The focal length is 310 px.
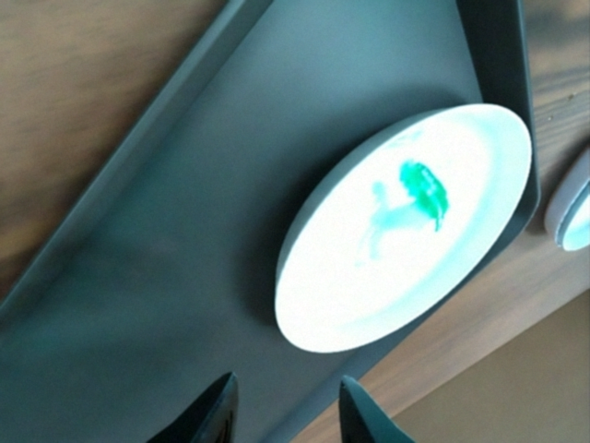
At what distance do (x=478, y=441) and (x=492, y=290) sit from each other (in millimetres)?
345

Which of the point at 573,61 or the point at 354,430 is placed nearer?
the point at 354,430

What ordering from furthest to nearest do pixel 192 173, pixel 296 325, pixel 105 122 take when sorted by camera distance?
1. pixel 296 325
2. pixel 192 173
3. pixel 105 122

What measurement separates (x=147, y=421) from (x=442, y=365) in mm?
488

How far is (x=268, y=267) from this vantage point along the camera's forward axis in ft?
0.587

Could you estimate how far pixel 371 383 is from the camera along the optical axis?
0.407 metres

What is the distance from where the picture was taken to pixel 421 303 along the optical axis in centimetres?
26.0

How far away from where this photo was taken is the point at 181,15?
96mm

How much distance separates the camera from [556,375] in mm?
608

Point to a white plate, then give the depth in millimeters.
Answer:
(411, 197), 189 millimeters

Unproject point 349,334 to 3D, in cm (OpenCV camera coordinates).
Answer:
(4.3, 8.8, 24.0)

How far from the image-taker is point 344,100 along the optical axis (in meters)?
0.136

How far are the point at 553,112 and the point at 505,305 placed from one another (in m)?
0.358

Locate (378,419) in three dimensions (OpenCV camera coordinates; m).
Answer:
(0.022, 0.053, 0.082)

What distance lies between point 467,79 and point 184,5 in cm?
14.2

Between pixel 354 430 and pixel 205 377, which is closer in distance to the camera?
pixel 354 430

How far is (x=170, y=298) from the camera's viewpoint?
0.160 m

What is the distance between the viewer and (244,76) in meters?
0.112
